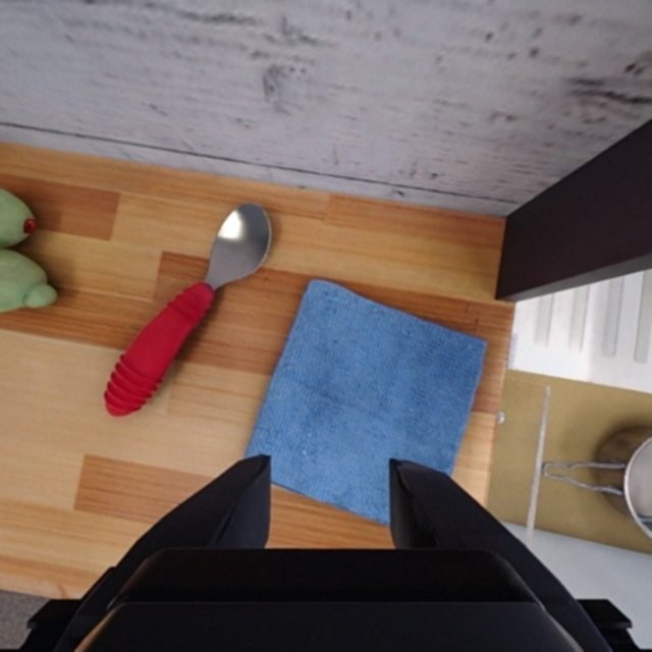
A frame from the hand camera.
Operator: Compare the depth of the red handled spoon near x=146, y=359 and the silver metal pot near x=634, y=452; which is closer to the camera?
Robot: The red handled spoon.
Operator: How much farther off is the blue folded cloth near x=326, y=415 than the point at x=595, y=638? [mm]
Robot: Approximately 90 mm.
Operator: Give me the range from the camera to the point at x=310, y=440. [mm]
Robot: Approximately 117 mm.
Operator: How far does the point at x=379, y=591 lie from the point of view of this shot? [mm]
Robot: Approximately 14 mm.
